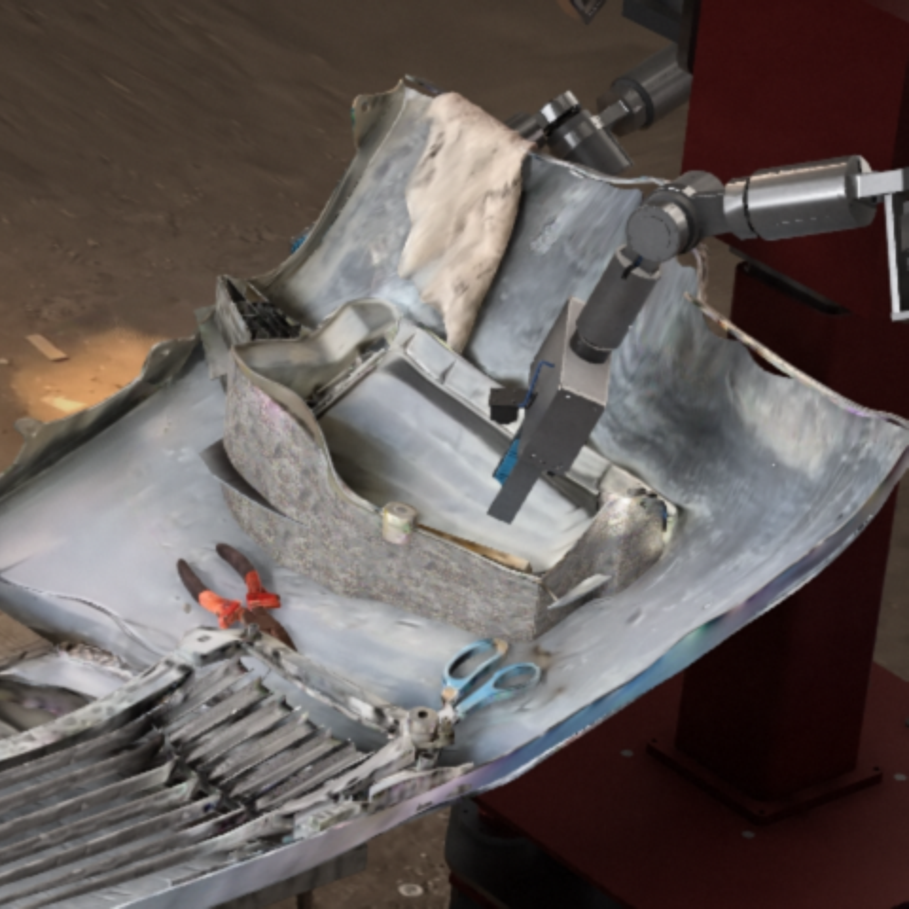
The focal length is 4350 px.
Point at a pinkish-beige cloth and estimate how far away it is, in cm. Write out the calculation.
Position in the image: (449, 220)
Endpoints: (427, 304), (485, 112)
Size in pixels = sqrt((485 - 427)**2 + (304 - 112)**2) = 201 px
Real size ~ 18.8 cm
Depth = focal length * real size / size in pixels = 4350 * 18.8 / 201 = 406.9 cm
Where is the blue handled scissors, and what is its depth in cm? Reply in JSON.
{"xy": [455, 684], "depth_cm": 381.5}
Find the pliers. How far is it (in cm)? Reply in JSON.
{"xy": [230, 608], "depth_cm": 393.9}
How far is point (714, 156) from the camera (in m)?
4.06
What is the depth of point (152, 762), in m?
3.73
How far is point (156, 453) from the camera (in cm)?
410.2
